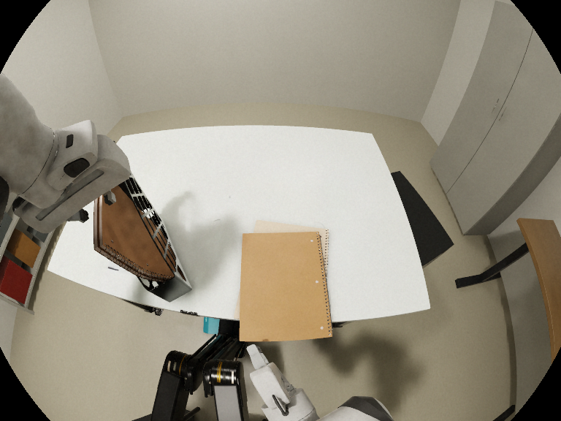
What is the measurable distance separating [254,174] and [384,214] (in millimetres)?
436

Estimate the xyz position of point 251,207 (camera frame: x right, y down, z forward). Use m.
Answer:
(-0.083, -0.009, 0.617)

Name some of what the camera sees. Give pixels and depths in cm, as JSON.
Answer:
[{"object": "brown spiral book", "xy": [290, 297], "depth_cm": 44.7}, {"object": "black book holder", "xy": [169, 287], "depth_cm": 39.4}, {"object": "spiral notebook", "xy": [272, 229], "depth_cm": 56.3}]

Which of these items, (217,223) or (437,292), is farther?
(437,292)

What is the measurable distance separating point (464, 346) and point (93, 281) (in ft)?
6.619

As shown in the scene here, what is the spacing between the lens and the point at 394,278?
49.0 centimetres

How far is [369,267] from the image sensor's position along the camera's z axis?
51.1cm

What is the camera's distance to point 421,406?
0.697m

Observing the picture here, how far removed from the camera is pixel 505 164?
0.893 metres

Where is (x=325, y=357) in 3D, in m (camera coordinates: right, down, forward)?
(0.243, 0.791, 0.957)

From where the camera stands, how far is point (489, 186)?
42.34 inches

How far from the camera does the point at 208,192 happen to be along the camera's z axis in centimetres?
64.7

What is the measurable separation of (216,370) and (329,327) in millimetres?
386

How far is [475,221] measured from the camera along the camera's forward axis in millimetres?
1230

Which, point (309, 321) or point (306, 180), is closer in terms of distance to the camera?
point (309, 321)

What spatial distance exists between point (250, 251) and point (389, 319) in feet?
3.523

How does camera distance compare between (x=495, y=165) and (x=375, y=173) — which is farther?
(x=495, y=165)

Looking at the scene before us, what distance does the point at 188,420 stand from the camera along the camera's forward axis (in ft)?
2.079
